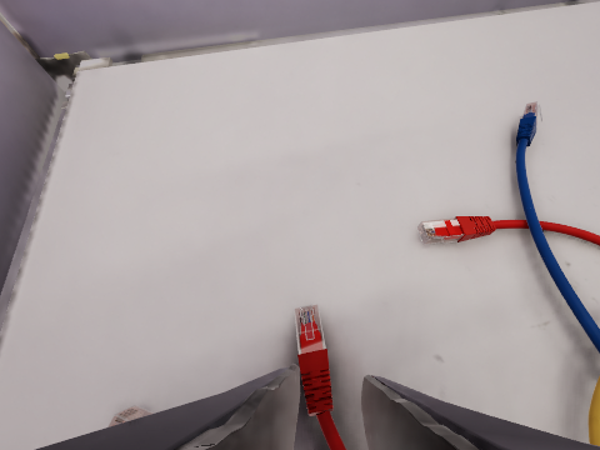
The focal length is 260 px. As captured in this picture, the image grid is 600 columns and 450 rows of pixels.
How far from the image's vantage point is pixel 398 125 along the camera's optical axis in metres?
0.198

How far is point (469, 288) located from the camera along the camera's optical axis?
129 millimetres

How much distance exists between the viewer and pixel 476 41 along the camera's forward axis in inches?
10.11

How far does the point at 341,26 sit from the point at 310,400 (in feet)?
1.251

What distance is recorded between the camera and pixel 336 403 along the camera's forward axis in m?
0.111

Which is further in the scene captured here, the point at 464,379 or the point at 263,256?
the point at 263,256

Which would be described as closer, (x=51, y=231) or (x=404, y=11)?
(x=51, y=231)

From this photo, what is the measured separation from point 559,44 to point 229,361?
1.382ft

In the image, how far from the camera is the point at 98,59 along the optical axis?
29.4cm

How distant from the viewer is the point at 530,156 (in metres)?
0.172

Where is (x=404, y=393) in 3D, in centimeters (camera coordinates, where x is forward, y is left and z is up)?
(5.2, -2.2, -3.5)

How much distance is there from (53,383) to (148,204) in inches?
3.81

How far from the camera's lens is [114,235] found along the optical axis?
0.538ft

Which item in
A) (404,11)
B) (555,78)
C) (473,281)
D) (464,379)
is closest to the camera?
(464,379)

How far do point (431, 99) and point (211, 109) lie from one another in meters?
0.186

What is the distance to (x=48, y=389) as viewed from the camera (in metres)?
0.125

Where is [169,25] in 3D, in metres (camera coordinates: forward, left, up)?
(0.286, 0.133, 0.209)
